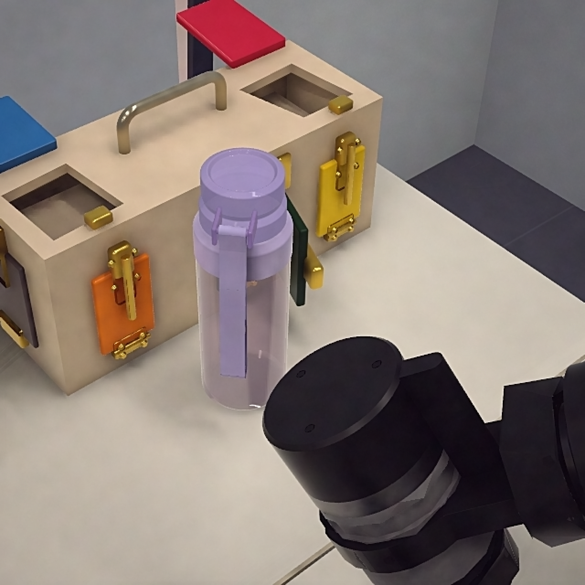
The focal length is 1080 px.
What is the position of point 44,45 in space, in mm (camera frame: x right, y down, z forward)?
(-306, -305, 1330)

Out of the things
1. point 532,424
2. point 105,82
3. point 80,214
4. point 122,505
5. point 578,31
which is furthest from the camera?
point 578,31

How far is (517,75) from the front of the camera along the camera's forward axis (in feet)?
6.805

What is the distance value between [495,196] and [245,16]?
4.418 ft

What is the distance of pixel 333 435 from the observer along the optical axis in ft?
1.439

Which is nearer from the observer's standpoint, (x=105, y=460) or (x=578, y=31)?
(x=105, y=460)

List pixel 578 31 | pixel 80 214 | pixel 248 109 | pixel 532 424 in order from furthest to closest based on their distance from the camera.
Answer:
pixel 578 31, pixel 248 109, pixel 80 214, pixel 532 424

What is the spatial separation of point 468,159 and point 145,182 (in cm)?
156.4

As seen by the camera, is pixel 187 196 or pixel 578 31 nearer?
pixel 187 196

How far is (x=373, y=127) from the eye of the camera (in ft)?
2.714

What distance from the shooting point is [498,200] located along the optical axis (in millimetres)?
2114

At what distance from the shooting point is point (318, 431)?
0.445m

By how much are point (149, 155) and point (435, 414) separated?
368 mm

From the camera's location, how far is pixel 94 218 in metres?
0.687

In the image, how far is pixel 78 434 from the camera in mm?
731

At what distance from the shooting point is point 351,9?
5.774 feet

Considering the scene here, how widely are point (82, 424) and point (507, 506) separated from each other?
368mm

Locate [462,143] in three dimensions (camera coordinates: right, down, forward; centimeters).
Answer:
(35.0, -30.7, 221.8)

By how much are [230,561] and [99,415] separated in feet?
0.490

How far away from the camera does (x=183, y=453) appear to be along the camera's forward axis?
28.38 inches

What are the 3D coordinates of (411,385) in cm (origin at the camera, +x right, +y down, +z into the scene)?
(4.9, 3.8, 44.7)

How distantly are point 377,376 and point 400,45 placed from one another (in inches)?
60.14
